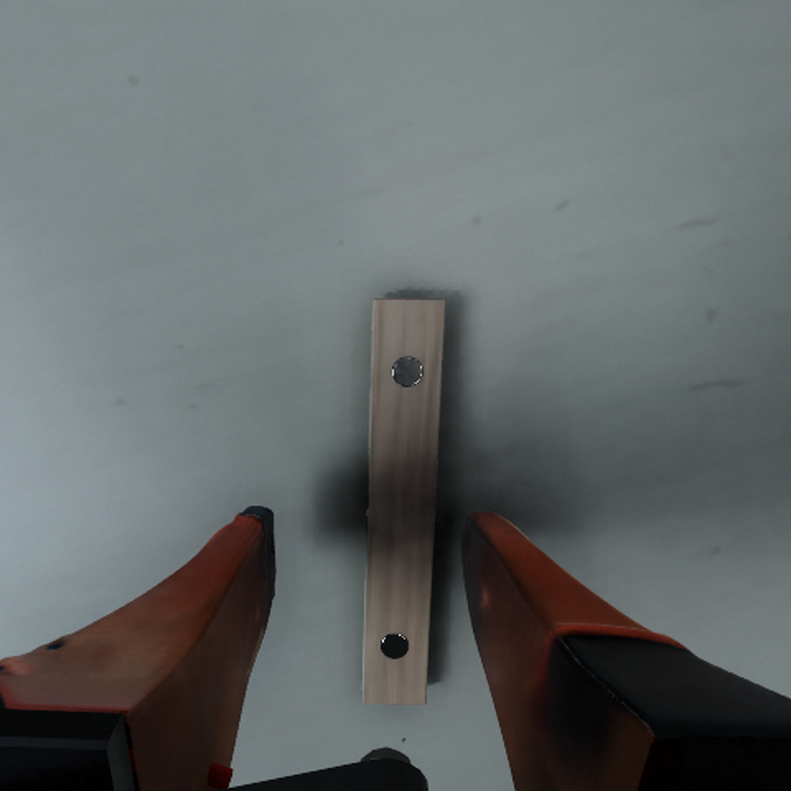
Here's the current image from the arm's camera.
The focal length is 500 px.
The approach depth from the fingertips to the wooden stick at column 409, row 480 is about 1.1cm.
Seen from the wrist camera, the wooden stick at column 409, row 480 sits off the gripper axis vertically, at 1.0cm up.
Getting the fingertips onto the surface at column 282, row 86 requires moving 2.3cm to the left, 10.2cm up and 3.3cm forward.
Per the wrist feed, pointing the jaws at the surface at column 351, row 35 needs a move up.
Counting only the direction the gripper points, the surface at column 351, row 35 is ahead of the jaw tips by 3.6cm.
